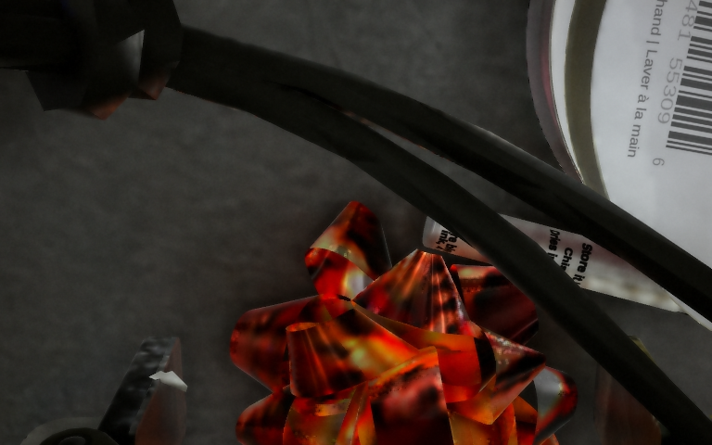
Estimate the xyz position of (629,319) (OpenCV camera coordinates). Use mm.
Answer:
(62, 22, 191)

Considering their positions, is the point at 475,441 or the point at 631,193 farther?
the point at 475,441

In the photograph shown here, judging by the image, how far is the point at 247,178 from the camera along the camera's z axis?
185 mm

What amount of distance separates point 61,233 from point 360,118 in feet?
0.437

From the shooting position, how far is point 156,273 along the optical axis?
19.1 cm

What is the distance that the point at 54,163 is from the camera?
0.604 feet

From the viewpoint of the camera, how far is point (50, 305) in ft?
0.633

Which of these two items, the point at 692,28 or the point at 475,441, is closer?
the point at 692,28

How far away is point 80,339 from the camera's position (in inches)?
7.66

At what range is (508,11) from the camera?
17.4 centimetres

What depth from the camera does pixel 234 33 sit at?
17.7cm

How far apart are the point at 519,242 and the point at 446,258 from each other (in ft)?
0.390

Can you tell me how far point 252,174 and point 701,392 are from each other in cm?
11.4

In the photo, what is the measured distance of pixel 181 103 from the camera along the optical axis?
0.181m

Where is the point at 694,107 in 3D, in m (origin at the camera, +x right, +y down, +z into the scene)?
(0.053, -0.018, 0.132)

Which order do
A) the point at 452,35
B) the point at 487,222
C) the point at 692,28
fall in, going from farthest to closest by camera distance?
the point at 452,35
the point at 692,28
the point at 487,222

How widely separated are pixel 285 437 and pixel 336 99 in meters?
0.127
